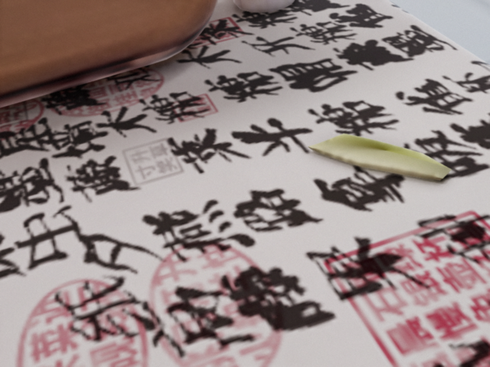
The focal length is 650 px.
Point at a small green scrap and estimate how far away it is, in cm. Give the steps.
Pixel: (387, 154)
Edge pixels: (322, 141), (448, 173)
Size in pixels = sqrt((448 - 322)^2 + (173 - 141)^2) = 130 px
True size: about 4.0 cm
Depth = focal length * true size / size in pixels = 650 * 4.0 / 130 = 20.0 cm
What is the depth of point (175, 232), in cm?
18.3
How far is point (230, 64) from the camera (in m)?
0.261
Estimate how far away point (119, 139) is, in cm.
22.5
